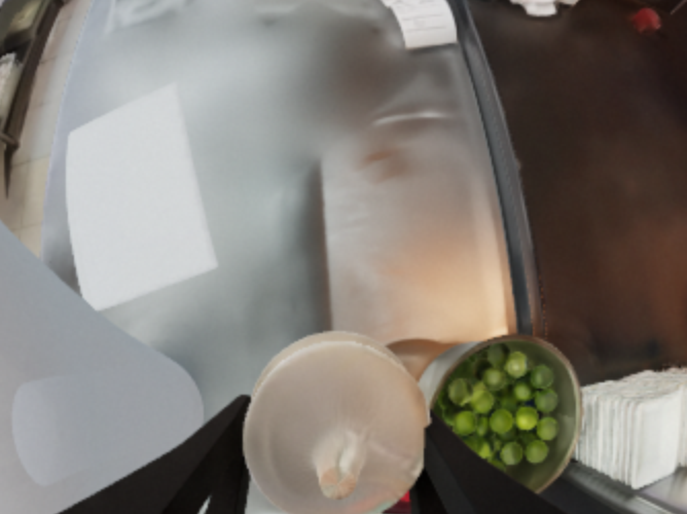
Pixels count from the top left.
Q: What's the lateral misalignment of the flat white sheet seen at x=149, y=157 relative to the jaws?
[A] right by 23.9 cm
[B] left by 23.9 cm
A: B
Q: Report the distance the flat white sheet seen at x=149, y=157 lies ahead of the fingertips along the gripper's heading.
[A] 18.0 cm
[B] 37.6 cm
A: B
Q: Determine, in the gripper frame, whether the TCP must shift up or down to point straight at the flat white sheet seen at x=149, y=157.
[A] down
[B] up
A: B
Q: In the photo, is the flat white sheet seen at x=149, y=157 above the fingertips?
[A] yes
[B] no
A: A
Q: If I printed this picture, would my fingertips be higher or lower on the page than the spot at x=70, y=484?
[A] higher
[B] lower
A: A
